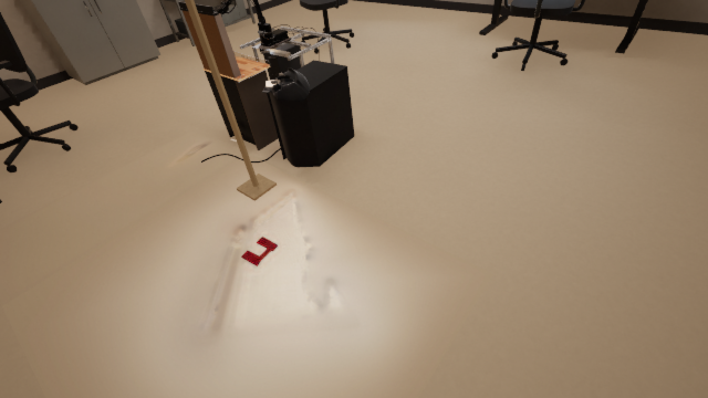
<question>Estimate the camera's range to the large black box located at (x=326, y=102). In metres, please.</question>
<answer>2.14 m.</answer>
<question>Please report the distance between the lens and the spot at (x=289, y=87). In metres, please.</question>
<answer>1.95 m.</answer>
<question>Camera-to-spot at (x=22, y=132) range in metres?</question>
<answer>2.70 m.</answer>
